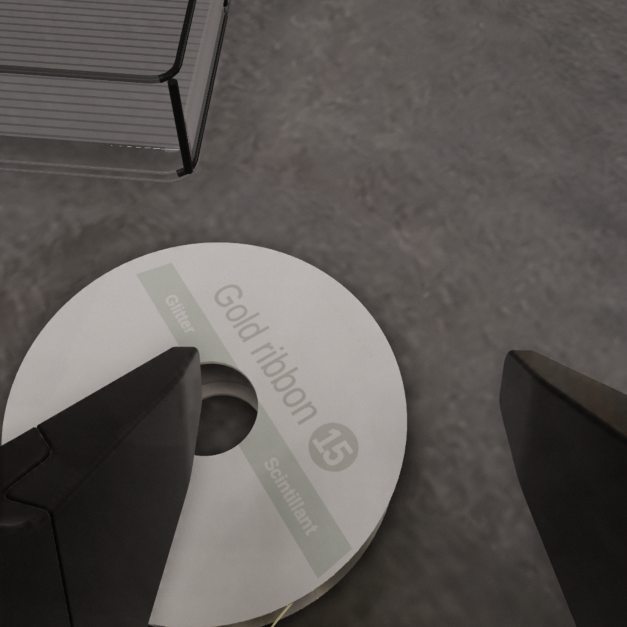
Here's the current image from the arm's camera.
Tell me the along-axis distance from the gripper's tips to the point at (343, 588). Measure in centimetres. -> 0.9 cm or so.
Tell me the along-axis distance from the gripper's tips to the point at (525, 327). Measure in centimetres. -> 6.0 cm or so.
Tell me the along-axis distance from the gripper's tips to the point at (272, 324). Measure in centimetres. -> 3.9 cm or so.
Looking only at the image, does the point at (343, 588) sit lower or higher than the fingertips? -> The point at (343, 588) is lower in the image.
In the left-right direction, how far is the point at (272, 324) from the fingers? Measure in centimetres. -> About 1.5 cm left.
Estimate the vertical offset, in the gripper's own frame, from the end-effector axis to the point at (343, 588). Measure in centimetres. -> Move 5.6 cm down.
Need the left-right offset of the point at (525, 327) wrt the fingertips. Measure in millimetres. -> Estimate: 49 mm right.
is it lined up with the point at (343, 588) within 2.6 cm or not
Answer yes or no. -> no
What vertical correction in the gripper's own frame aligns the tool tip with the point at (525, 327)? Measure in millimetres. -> Shift 19 mm down.
